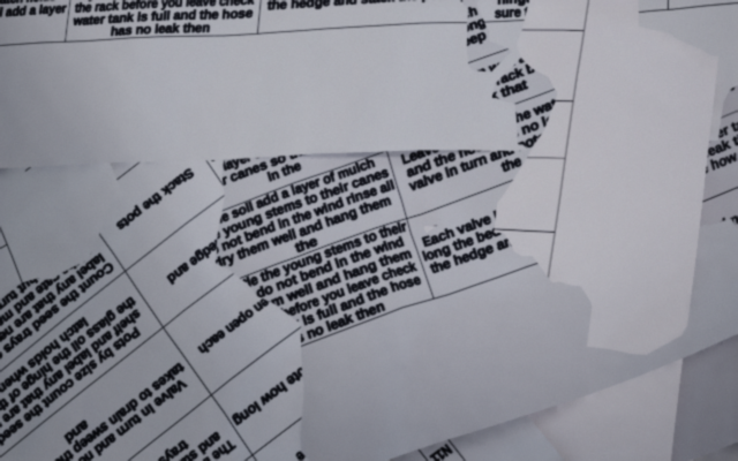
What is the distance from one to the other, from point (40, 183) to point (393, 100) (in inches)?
3.11

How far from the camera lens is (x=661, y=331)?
41.1cm

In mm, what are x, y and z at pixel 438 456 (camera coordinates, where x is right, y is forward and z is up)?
(14, 415, -45)

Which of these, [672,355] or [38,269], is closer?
[672,355]

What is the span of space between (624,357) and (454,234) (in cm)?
4.3

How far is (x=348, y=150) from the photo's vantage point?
0.432 meters

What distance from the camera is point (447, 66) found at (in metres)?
0.434

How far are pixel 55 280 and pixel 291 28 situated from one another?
0.073 meters

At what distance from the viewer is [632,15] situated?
0.427 m

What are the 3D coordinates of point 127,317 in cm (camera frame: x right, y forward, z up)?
(-5.0, 43.5, -1.8)

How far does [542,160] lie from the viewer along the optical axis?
1.392 feet

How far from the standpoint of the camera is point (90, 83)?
0.451 m

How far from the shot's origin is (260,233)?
1.420ft

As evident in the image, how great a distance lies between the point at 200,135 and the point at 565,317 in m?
0.088

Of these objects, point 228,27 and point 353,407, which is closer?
point 353,407

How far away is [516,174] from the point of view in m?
0.426
